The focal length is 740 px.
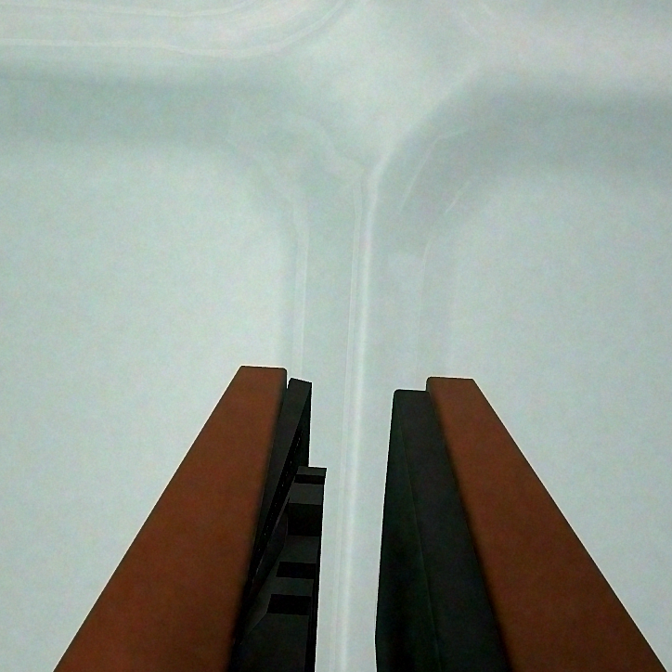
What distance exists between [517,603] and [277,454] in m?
0.02

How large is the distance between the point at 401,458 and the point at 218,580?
0.02 meters

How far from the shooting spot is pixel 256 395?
0.196ft

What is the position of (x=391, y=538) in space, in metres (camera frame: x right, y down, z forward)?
(0.005, 0.017, 0.060)

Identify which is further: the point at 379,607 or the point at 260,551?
the point at 379,607

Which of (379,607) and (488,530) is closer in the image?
(488,530)

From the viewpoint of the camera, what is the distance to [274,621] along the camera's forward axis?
0.04 m

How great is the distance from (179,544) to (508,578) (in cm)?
1.8

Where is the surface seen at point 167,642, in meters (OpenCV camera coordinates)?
(-0.007, 0.014, 0.033)

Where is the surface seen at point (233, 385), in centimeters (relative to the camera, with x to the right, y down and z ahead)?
(-0.9, 0.4, 6.1)

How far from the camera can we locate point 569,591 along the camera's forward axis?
3.8 cm

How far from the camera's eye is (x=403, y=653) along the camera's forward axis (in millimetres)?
48

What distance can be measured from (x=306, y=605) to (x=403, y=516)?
17mm

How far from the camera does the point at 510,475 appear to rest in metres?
0.05

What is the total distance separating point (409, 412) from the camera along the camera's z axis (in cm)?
6.0

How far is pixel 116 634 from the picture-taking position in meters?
0.03

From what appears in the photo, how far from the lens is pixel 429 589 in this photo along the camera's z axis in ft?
0.13

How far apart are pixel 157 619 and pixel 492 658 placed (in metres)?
0.02

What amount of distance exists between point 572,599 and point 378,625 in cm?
3.4

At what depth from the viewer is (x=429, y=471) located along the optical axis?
0.05 meters
